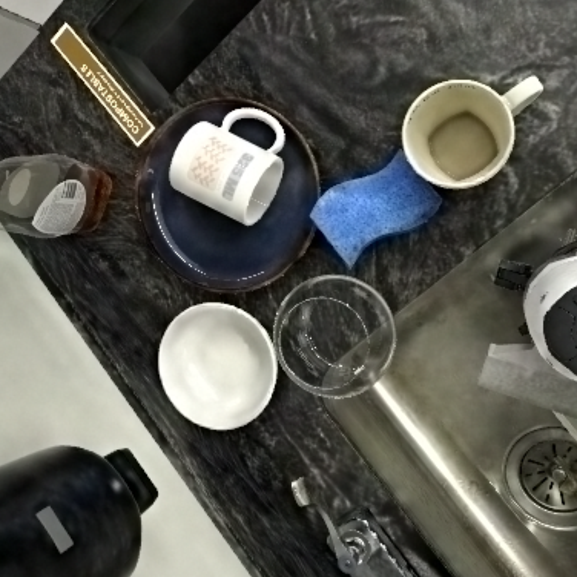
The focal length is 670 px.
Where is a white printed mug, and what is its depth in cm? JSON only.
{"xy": [201, 154], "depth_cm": 69.2}
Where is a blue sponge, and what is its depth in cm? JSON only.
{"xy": [379, 194], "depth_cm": 67.6}
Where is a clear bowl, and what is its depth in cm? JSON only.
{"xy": [342, 344], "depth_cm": 72.7}
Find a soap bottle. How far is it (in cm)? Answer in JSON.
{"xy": [71, 197], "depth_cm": 75.5}
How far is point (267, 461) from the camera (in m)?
0.765
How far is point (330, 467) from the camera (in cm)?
73.9
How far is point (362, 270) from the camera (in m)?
0.722
